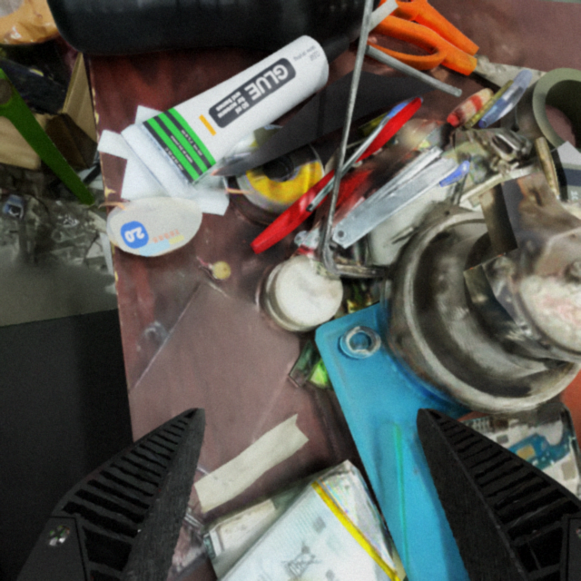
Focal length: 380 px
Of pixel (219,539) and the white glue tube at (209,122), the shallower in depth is pixel (219,539).
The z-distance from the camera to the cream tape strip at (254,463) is 19.9 cm.
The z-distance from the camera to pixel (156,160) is 21.2 cm.
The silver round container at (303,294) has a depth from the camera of 20.0 cm.
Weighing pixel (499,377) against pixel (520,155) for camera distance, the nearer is pixel (499,377).
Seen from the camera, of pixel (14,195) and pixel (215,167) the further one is pixel (14,195).
